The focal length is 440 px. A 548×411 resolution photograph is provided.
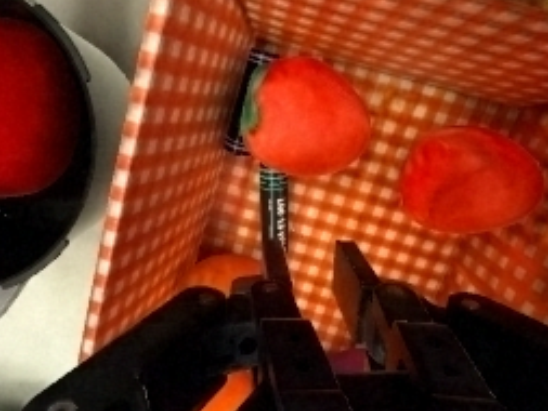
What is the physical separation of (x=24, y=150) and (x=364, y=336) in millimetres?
147

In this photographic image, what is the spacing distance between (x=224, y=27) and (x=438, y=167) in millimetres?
103

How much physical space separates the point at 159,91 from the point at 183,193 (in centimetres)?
5.8

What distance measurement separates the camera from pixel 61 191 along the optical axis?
8.75 inches

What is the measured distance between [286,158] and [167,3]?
0.251 feet

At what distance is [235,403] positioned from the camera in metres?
0.23

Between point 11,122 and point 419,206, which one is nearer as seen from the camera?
point 11,122

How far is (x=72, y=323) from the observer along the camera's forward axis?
26.1cm

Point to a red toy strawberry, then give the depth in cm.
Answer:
(310, 98), 16.6 cm

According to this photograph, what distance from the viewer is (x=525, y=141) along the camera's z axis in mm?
208

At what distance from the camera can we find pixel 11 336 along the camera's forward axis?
263mm

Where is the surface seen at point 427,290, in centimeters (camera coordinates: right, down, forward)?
(7.8, 4.4, 25.0)

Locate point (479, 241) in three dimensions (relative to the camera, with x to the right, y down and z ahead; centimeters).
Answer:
(9.6, 1.6, 22.6)

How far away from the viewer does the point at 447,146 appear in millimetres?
185

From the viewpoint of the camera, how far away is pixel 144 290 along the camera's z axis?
176 mm

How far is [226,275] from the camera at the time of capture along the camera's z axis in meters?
0.21

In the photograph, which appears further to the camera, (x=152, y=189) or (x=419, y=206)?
(x=419, y=206)
